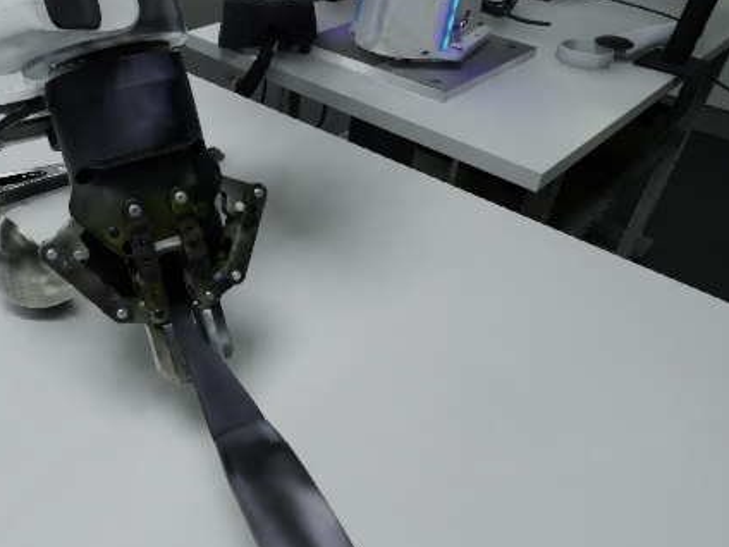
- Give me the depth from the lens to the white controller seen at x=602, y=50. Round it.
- 101 cm, roughly.
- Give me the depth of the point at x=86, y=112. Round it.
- 28 cm, roughly.
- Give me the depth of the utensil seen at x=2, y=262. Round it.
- 41 cm, roughly.
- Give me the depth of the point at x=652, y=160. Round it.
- 144 cm, roughly.
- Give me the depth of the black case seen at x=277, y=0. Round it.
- 88 cm, roughly.
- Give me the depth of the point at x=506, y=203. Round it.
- 124 cm, roughly.
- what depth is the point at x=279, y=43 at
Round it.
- I'd estimate 89 cm.
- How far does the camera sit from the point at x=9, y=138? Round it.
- It's 35 cm away.
